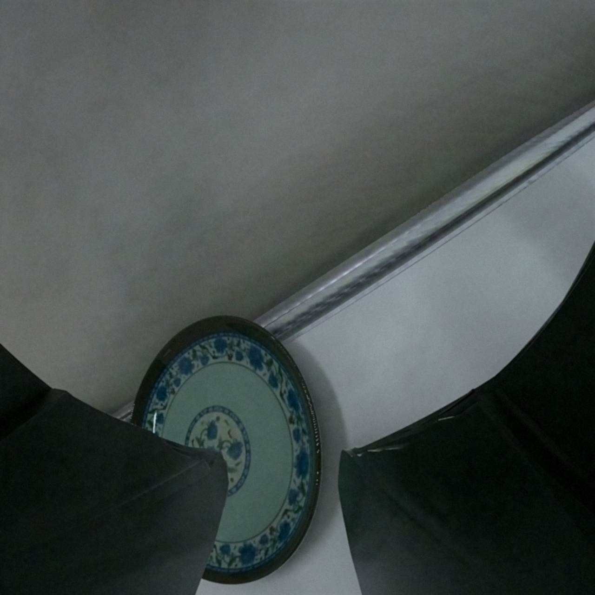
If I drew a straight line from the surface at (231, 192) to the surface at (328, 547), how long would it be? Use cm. 17.7 centimetres
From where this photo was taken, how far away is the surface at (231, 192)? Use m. 0.150 metres
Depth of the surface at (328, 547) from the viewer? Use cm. 10.5 centimetres
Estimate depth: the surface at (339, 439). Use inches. 4.9 inches
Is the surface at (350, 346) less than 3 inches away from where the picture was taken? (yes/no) no
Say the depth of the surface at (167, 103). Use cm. 10.3 centimetres
